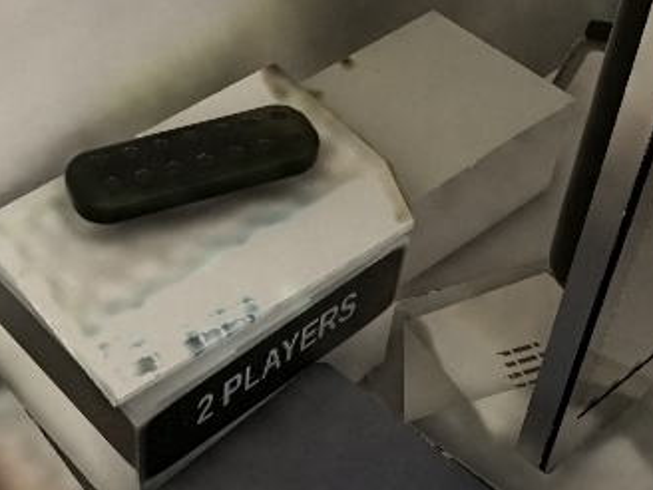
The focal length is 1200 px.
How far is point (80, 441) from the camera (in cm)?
52.0
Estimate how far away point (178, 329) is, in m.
0.478
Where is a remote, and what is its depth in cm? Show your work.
Pixel: (281, 130)
Edges: (67, 195), (318, 132)
Apparent size = sqrt((318 - 67)^2 + (195 - 132)^2) = 259 px
Actual size ≈ 11.4 cm
Depth = focal length * actual size / apparent size = 1200 * 11.4 / 259 = 52.8 cm
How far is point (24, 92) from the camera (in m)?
0.506
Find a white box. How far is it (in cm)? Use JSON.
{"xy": [367, 323], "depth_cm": 54.0}
